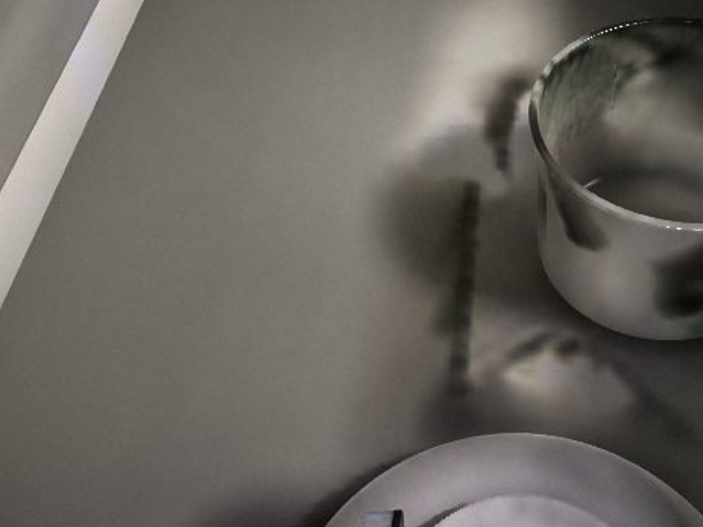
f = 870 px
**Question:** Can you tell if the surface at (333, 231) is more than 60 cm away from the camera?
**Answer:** No.

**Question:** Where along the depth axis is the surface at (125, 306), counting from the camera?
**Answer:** 36.7 cm.

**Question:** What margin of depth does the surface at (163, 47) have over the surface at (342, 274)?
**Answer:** 11.1 cm.

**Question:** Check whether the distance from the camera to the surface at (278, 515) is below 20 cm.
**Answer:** No.

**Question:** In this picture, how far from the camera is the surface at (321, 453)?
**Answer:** 31.2 cm.

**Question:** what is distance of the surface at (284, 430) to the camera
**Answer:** 32.0 cm.

